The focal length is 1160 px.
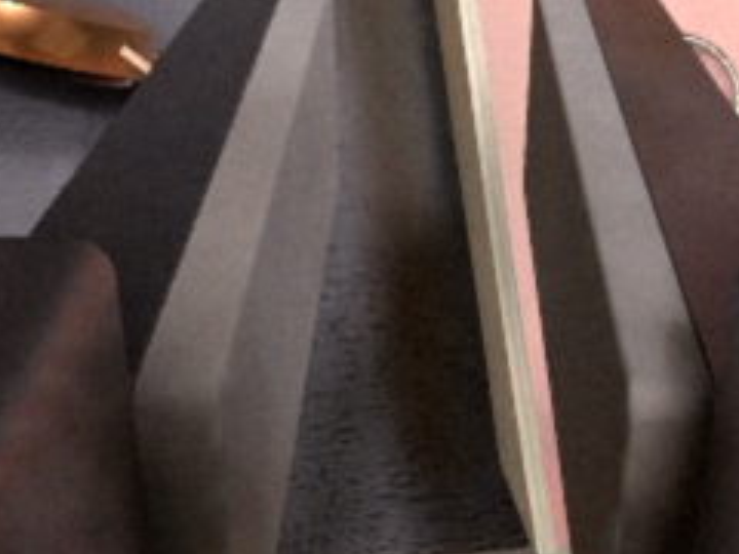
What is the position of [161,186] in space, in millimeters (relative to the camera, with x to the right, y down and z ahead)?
(-9, -4, 53)

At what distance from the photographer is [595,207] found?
5.2 centimetres

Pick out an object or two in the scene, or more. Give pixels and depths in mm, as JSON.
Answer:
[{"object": "watch", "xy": [109, 32], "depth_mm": 151}]

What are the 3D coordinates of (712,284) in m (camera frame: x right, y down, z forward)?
(0.014, 0.000, 0.046)

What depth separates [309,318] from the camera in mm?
71

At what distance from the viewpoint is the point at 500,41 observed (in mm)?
167

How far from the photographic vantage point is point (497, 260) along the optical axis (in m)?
0.120

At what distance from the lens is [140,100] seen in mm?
61

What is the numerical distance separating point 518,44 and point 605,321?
12.6 centimetres

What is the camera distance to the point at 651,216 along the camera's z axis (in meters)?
0.051

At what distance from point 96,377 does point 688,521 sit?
0.073 feet

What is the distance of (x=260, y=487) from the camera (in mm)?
52

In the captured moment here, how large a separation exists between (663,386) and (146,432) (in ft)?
0.061

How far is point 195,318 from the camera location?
0.045 meters
